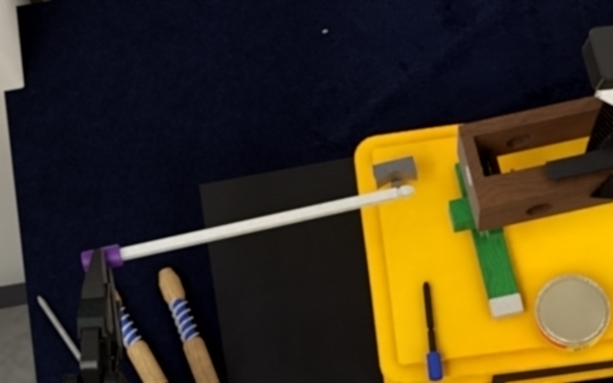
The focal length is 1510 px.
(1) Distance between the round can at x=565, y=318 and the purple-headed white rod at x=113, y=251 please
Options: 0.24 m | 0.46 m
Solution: 0.46 m
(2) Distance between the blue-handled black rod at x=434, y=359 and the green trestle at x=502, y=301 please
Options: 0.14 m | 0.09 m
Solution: 0.09 m
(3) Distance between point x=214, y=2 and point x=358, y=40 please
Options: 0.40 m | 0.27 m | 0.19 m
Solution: 0.19 m
